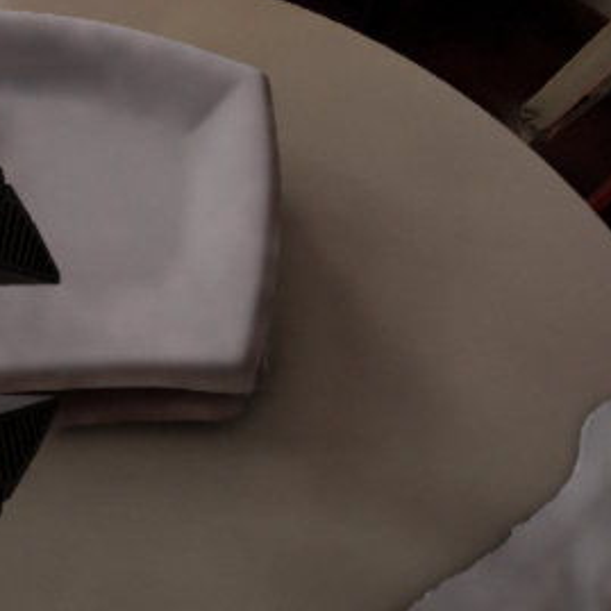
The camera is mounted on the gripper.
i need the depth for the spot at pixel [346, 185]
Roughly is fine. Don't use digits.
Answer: thirty-six centimetres
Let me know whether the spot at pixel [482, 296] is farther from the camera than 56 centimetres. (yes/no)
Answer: no
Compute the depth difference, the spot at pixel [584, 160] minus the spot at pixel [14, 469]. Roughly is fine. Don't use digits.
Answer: one hundred twenty-seven centimetres
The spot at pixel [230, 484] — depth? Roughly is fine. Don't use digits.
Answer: twenty-six centimetres
